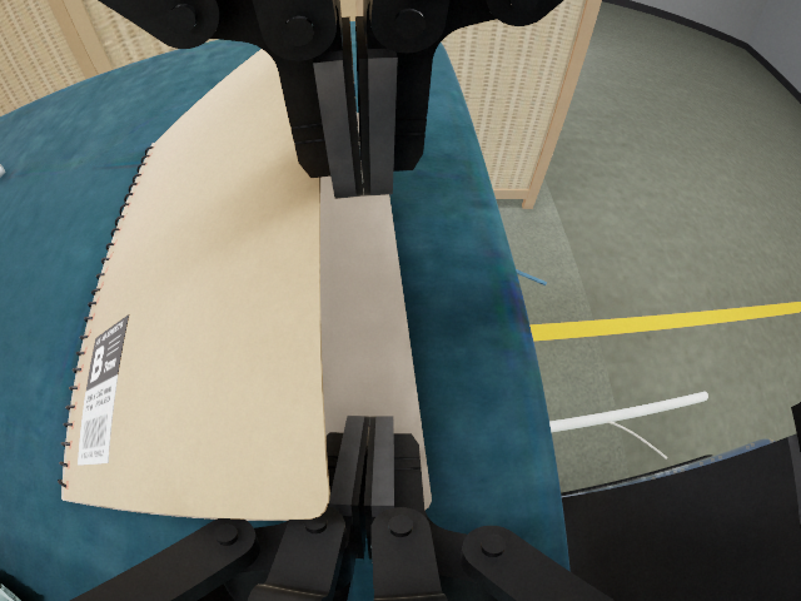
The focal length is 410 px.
What vertical jog, in the tool frame, puts the fingertips in line with the spot at (138, 307)? (in inches) Digits only. Positive means up.
1.5
Aligning with the spot at (447, 69). Lateral correction? Vertical correction? (in inches) Digits only. Count right and up as positive.
1.7, 5.9
which way in the cam pic up or down so the jaws face the spot at (174, 207)
up
Find the left/right offset of the spot at (174, 207) relative to the tips of the gripper. (in inches) Digits only. Use signs: + is right.
-3.1
Which way should the end effector shift to line up with the spot at (138, 307), left or right?
left
